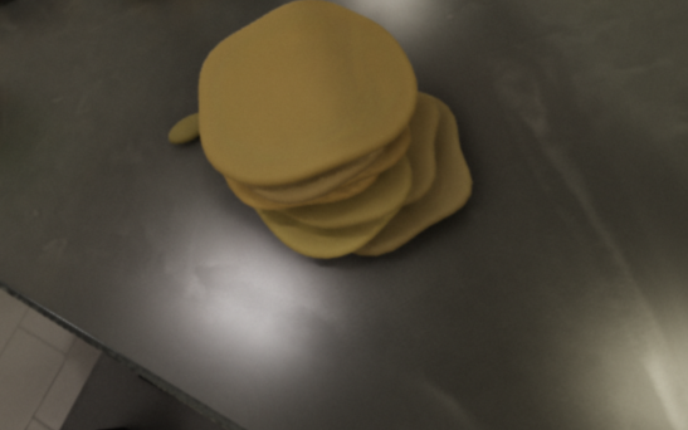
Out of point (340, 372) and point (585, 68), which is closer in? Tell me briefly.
It's point (340, 372).
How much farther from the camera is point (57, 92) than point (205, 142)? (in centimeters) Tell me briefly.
Point (57, 92) is 8 centimeters farther back.
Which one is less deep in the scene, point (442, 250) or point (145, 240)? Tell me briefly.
Pretty sure it's point (442, 250).
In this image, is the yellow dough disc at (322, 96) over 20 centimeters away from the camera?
no
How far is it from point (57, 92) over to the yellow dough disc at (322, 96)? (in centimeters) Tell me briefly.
My estimate is 17 centimeters.
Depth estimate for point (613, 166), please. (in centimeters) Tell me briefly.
About 14 centimeters from the camera.
